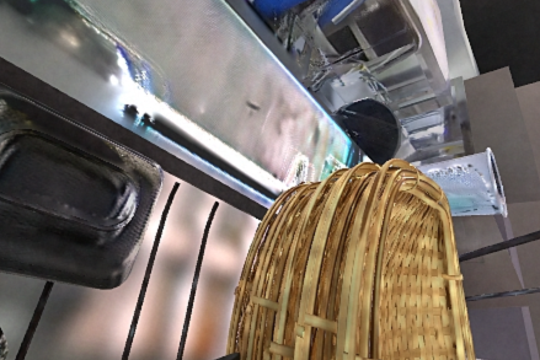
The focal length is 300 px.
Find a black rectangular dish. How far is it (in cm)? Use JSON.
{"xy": [38, 211], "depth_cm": 11.1}
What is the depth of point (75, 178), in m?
0.12
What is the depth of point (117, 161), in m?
0.14
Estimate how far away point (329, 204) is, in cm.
10.9
